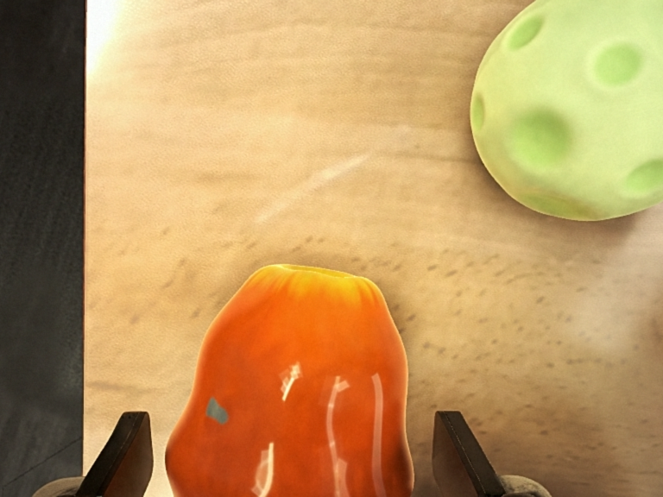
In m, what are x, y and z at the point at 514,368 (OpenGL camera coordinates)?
(0.070, -0.046, -0.201)

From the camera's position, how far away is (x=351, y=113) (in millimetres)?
176

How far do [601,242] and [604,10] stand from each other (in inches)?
3.77

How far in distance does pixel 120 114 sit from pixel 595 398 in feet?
0.681

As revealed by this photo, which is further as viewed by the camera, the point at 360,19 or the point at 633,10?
the point at 360,19

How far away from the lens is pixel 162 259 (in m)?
0.182

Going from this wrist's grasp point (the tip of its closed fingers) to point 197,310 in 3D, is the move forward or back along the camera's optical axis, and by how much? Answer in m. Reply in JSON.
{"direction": "forward", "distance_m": 0.020}

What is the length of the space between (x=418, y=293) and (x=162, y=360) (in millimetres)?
100

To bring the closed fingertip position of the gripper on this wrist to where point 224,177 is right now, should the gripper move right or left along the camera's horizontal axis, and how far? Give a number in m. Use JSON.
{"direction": "left", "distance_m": 0.025}

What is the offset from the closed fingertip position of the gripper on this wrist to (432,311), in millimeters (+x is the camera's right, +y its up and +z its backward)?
(51, 32, -26)

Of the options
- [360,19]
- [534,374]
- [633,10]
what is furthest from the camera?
[534,374]

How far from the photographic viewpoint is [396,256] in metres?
0.188

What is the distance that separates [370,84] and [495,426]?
141mm

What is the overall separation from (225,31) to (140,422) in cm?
12.6

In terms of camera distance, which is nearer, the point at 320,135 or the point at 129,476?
the point at 129,476

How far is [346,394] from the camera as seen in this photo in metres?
0.130

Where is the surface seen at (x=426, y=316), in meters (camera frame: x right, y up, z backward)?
(0.035, -0.025, -0.194)

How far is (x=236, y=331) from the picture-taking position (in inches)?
5.35

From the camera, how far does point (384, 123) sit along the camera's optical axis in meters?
0.177

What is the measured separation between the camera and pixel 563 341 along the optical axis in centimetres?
20.0

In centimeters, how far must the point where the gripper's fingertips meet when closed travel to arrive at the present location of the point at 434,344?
6.3

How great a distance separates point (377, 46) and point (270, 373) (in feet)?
0.369

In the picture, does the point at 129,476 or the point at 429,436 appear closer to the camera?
the point at 129,476

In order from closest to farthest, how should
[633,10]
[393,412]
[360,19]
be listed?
[633,10] → [393,412] → [360,19]

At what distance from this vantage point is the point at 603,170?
0.411 feet

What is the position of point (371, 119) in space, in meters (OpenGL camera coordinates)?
(0.014, 0.045, -0.176)

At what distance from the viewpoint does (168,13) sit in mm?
164
